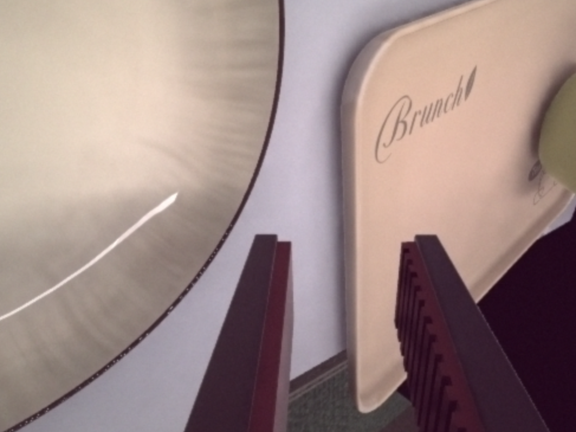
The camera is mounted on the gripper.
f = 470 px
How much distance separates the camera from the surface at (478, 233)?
38.4 cm
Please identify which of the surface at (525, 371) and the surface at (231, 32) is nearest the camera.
the surface at (231, 32)
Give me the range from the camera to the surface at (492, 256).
43.3 cm
